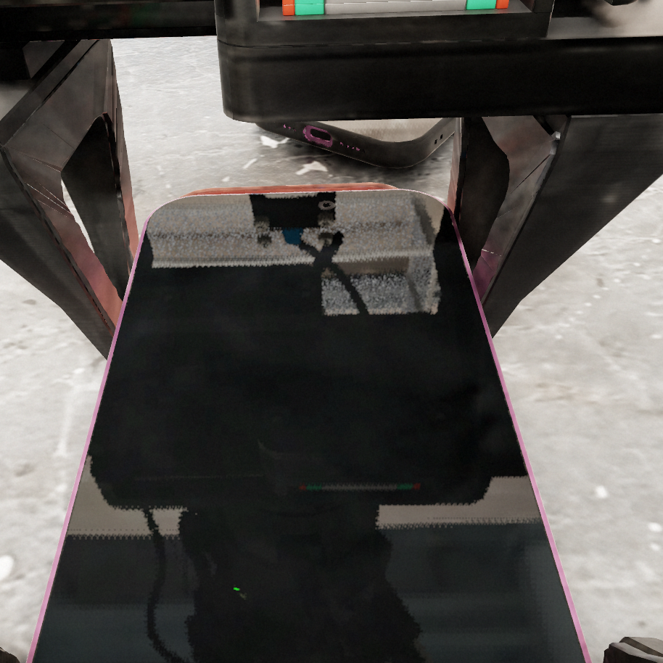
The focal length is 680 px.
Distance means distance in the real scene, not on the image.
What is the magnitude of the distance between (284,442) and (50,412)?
7.9 cm

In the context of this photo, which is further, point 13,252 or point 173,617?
point 13,252

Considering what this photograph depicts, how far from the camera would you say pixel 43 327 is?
18.1 cm

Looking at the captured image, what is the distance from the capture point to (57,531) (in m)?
0.14

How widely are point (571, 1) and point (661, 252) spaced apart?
0.12 metres

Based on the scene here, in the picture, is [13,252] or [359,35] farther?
[13,252]

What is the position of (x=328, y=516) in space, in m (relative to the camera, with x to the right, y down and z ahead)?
(-0.001, 0.027, 0.098)

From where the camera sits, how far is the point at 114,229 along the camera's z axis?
0.523ft

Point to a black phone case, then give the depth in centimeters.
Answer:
[421, 148], 23.9 centimeters

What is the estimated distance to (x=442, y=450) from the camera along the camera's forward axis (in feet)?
0.35

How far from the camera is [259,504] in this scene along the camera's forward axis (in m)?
0.10

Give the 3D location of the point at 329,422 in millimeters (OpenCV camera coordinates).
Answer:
(0, 15, 112)

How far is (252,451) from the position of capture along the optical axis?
10.7 cm

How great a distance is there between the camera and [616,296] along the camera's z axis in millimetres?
199

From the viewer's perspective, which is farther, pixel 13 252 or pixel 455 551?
pixel 13 252

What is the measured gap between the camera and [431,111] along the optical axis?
0.10 meters

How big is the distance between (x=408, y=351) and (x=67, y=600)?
0.07 metres

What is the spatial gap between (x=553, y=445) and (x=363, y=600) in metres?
0.08
